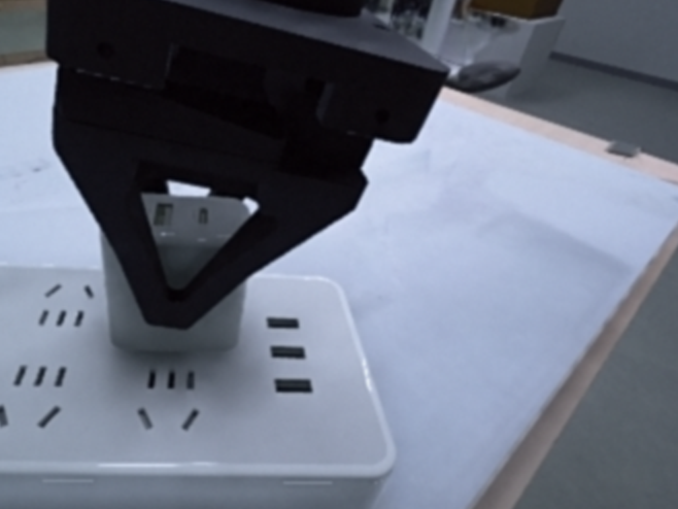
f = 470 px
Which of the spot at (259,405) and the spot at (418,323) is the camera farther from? the spot at (418,323)
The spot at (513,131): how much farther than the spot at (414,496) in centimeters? about 32.3 centimetres
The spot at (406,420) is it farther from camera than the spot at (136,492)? yes
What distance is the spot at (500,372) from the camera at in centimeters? about 23.3 centimetres
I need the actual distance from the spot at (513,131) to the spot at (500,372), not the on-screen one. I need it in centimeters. about 33.1 centimetres
